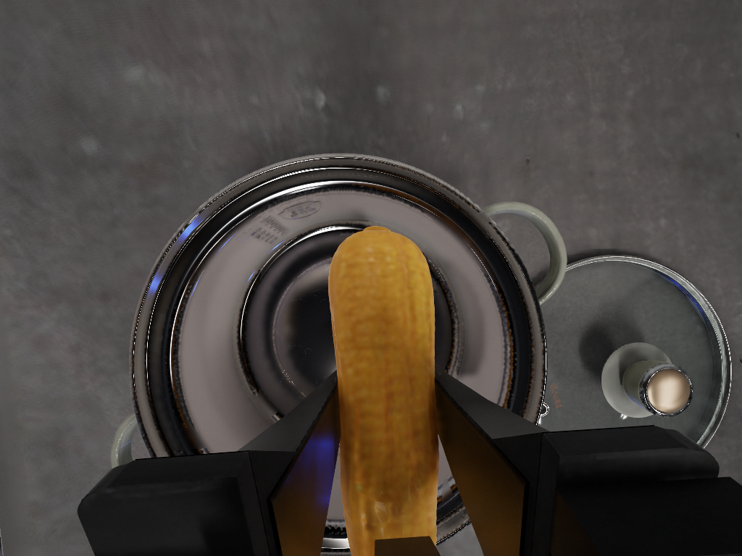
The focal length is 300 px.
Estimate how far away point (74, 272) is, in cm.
29.8
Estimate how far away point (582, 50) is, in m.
0.309
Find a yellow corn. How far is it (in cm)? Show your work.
Pixel: (368, 289)
Opposite edges: (338, 393), (434, 387)
Span in pixels = √((434 − 338)² + (393 − 387)²) = 96 px
Real span ≈ 3.4 cm
Distance from the camera = focal length × real span / span in pixels = 300 × 3.4 / 96 = 10.6 cm
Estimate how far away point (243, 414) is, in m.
0.228
